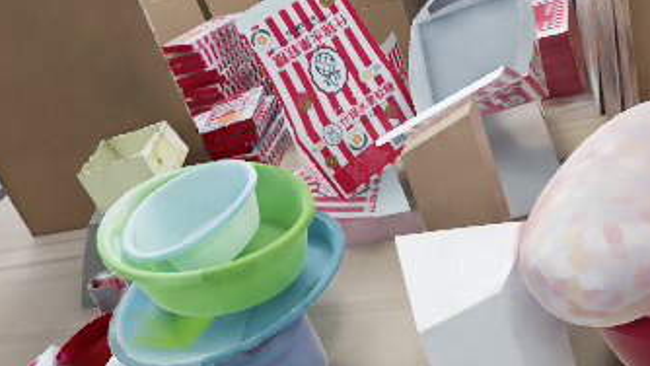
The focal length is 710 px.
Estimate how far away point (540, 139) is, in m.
1.229
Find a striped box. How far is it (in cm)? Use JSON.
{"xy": [312, 41], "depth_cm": 121.7}
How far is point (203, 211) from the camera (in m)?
1.029
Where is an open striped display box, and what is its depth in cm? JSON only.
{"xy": [479, 49], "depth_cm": 130.8}
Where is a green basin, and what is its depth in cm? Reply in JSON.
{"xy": [275, 267], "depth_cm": 87.6}
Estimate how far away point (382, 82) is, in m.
1.253
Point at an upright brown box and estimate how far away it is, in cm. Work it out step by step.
Pixel: (448, 152)
Edges: (409, 182), (493, 157)
Apparent size = √((493 − 409)² + (182 − 157)²) = 88 px
Actual size ≈ 12.1 cm
Depth = focal length × actual size ÷ apparent size = 710 × 12.1 ÷ 88 = 97.6 cm
